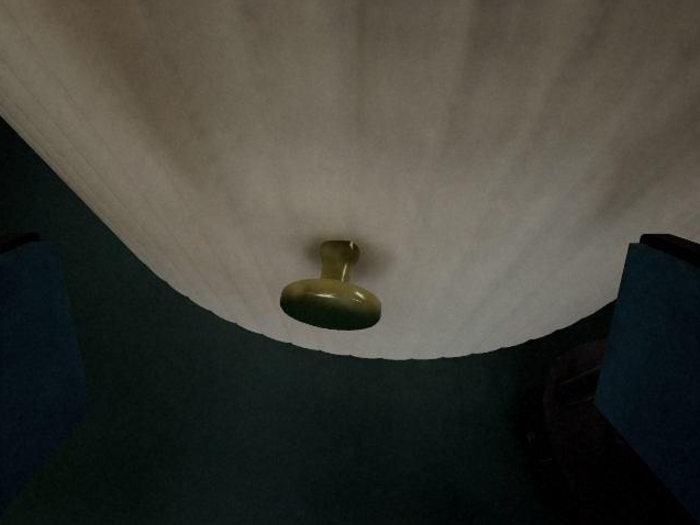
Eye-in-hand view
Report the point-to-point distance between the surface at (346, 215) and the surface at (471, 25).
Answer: 4.8 cm
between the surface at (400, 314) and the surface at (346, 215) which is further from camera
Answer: the surface at (400, 314)
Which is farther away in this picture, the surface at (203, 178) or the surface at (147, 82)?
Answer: the surface at (203, 178)
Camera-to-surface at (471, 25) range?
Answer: 5.4 cm
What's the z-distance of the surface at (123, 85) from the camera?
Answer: 7.4 cm
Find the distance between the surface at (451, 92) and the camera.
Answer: 6.3 cm
